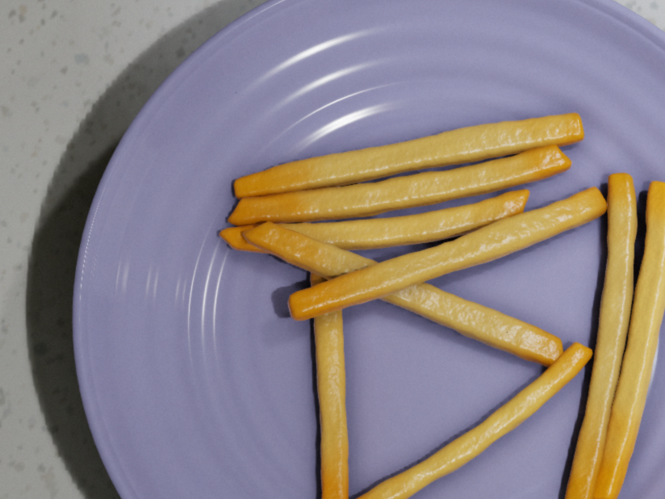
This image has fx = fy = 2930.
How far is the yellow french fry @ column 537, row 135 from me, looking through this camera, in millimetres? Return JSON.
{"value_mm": 797}
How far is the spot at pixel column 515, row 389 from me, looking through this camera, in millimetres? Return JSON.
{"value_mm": 789}
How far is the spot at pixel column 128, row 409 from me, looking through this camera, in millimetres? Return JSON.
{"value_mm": 777}
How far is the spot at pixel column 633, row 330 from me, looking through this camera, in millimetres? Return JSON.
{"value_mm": 783}
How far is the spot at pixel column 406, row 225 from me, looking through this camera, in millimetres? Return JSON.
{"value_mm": 792}
